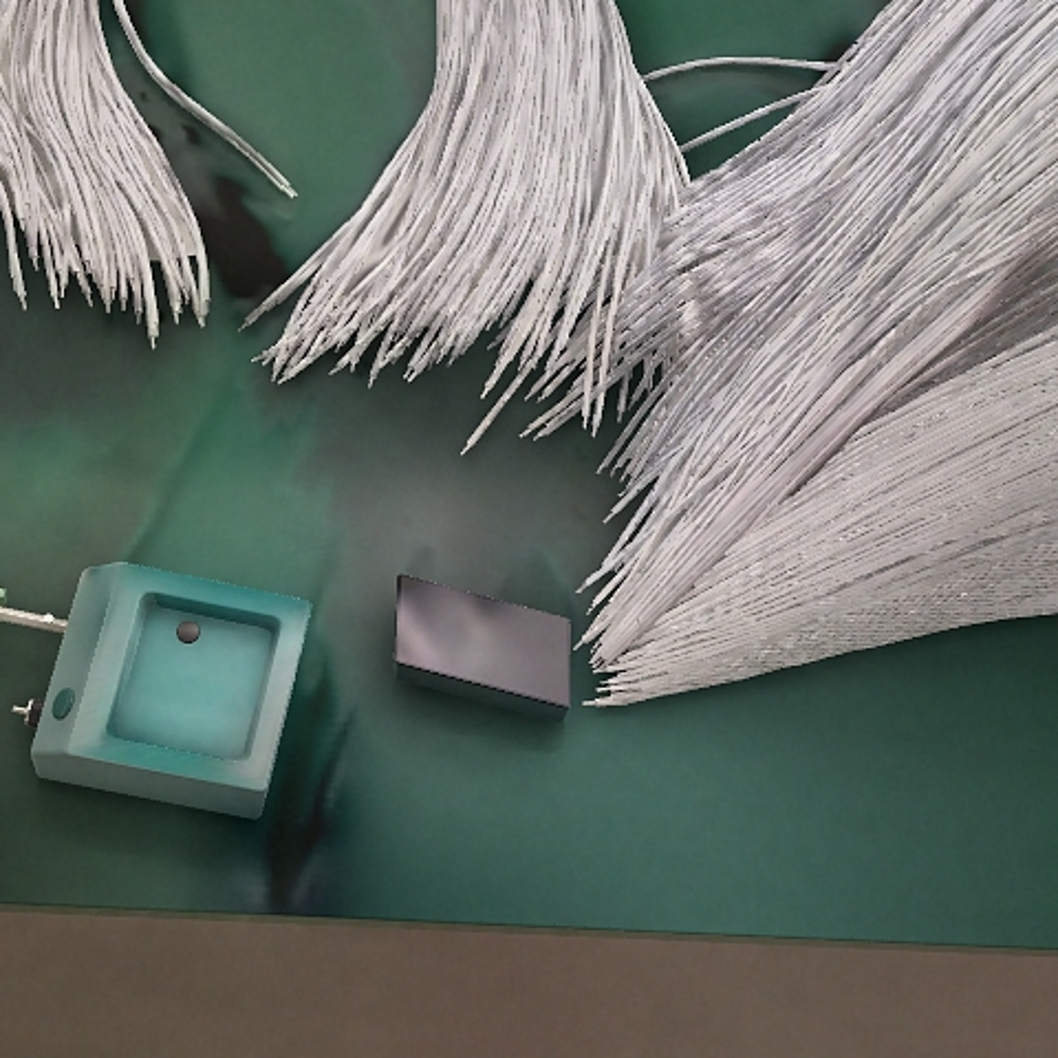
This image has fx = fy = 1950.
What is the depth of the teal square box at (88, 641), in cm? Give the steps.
True size ≈ 10.6 cm
Edges: (61, 782), (104, 564)
Apparent size = √((104 - 61)² + (782 - 564)²) = 222 px
Distance = focal length × true size / apparent size = 1950 × 10.6 / 222 = 93.1 cm
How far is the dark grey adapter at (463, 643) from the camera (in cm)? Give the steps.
True size ≈ 9.0 cm
Edges: (395, 625), (570, 672)
Apparent size = √((570 - 395)² + (672 - 625)²) = 181 px
Distance = focal length × true size / apparent size = 1950 × 9.0 / 181 = 97.0 cm
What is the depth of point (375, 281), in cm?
105.6
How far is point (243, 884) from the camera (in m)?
0.943
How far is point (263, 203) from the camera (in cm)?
106.4
